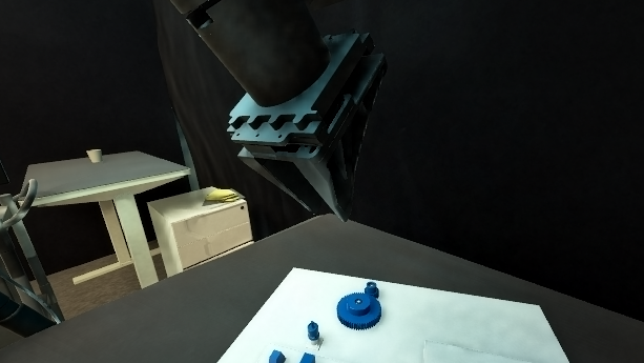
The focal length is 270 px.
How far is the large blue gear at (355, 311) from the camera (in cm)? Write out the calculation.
True span ≈ 6.0 cm
Edge pixels: (337, 311), (381, 311)
Span in the image = 381 - 337 = 44 px
Depth = focal length * true span / span in the image = 270 * 6.0 / 44 = 36.8 cm
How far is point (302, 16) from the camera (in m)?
0.135
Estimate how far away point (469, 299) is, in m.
0.390
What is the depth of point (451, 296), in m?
0.398
